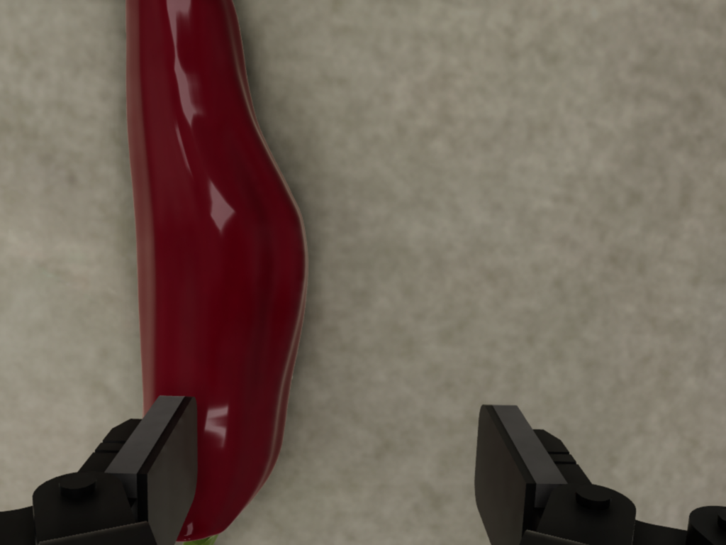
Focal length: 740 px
Q: how about point (338, 142), is it farther than 30 centimetres from the camera
(yes/no)
A: No.
Q: Of point (274, 337) and point (266, 540), which is a longer way from the camera?
A: point (266, 540)
Q: How far away from the viewer does point (61, 408) sit? [centimeters] A rough figure will do. Digits only.
A: 21
Q: How much distance separates the camera from point (424, 464)? [centimeters] A rough figure will do. Digits only.
A: 22
